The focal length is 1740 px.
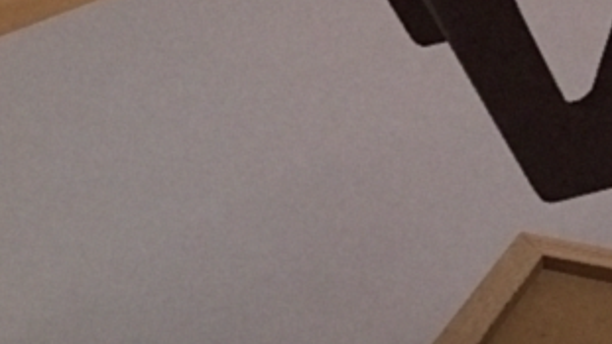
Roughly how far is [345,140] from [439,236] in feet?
0.223

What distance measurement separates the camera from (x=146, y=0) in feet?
2.089

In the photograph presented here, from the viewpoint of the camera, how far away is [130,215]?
0.482 meters

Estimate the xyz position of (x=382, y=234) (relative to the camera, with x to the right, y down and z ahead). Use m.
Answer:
(0.021, 0.017, 0.468)

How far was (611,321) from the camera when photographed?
37.4cm

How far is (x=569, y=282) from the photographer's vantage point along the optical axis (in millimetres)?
390

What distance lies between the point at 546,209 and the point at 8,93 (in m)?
0.182

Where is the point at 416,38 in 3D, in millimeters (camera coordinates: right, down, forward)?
(20, -24, 310)

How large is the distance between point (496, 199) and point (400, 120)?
61 millimetres

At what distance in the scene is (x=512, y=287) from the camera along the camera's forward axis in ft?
1.247

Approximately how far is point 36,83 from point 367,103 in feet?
0.350

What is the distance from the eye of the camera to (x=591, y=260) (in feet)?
1.282

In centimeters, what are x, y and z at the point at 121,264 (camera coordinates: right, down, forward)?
(-4.8, 2.4, 45.6)

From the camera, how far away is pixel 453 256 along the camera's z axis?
1.496 ft

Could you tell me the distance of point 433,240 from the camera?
464mm

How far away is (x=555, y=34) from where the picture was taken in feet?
1.975
